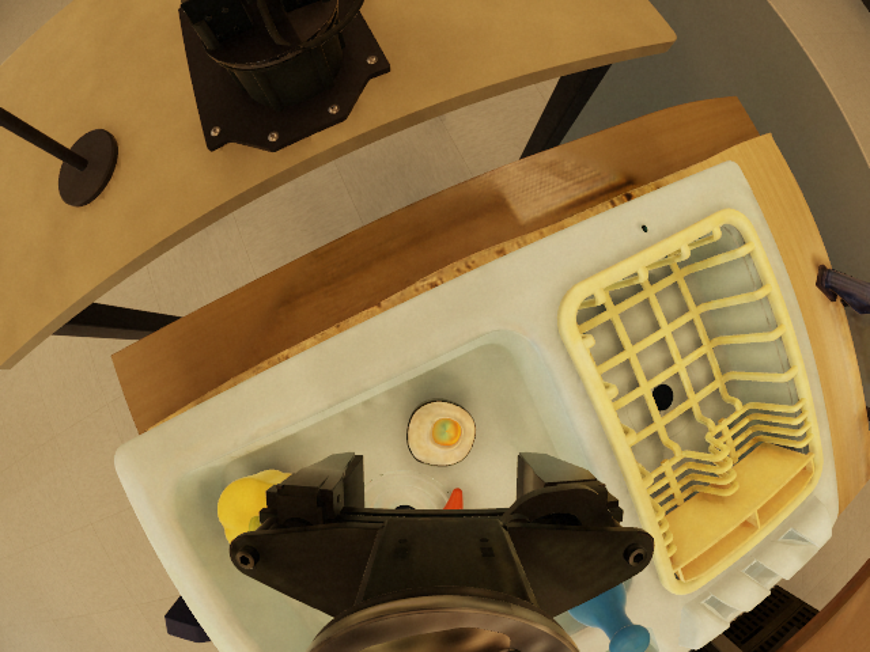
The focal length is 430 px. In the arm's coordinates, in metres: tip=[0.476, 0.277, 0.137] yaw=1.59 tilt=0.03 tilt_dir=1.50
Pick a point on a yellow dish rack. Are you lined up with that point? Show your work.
Yellow dish rack: at (718, 530)
Where the gripper would land: (435, 447)
Offset right in the image ~ 0.153 m
Offset up in the image ~ -0.052 m
Image right, in the arm's axes = (cos(yaw), sin(yaw)) = (cos(1.59), sin(1.59)) = (-0.019, 1.000)
Image up, in the arm's axes = (-sin(yaw), cos(yaw)) = (-1.000, -0.019)
Move = offset right * image right + offset up * image up = 0.153 * (-0.019, 1.000) + (-0.052) * (-1.000, -0.019) = (0.049, 0.154) m
Goal = tip + move = (0.476, 0.277) + (0.049, 0.154) = (0.525, 0.431) m
Length of the move = sqrt(0.049**2 + 0.154**2) = 0.162 m
Lined up (within 0.02 m)? 0.162 >= 0.02, so no
